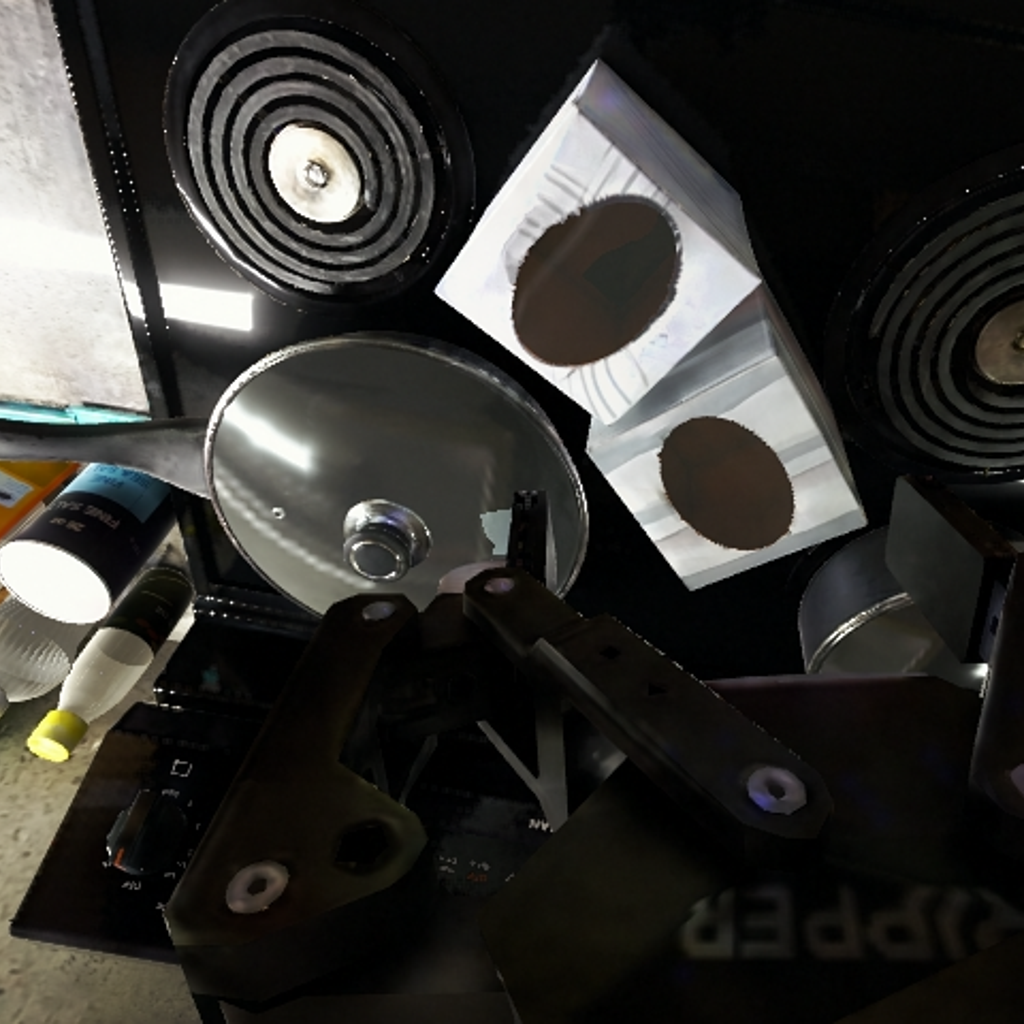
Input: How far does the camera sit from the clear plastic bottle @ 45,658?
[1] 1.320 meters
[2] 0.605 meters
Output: 2
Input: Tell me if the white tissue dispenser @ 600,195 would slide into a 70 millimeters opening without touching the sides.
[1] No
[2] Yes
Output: 1
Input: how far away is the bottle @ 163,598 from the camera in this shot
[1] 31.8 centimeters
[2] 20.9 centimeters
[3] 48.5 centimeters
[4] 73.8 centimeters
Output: 4
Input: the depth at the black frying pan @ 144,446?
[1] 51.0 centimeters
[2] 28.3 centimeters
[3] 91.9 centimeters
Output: 1
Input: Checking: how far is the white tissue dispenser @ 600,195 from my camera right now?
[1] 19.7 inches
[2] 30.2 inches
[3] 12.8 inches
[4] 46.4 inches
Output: 3
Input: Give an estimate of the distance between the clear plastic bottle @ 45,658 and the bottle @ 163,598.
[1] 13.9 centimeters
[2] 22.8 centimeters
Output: 1
